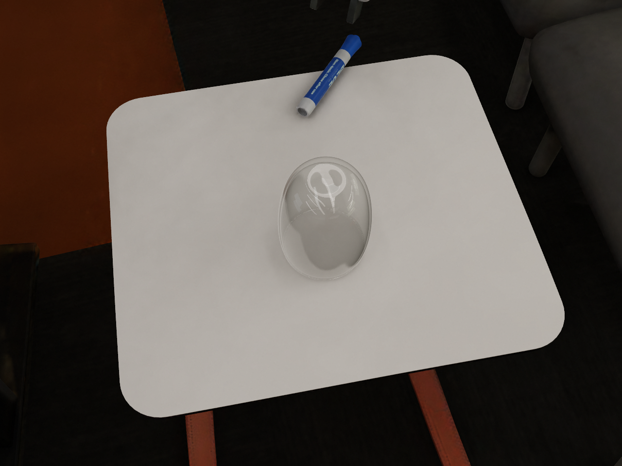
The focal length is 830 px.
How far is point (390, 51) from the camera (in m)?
1.746
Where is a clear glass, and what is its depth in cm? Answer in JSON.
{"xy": [320, 248], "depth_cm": 73.4}
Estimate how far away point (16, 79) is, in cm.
169.9
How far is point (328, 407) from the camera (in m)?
1.378
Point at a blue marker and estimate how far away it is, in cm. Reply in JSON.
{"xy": [316, 90], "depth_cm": 88.5}
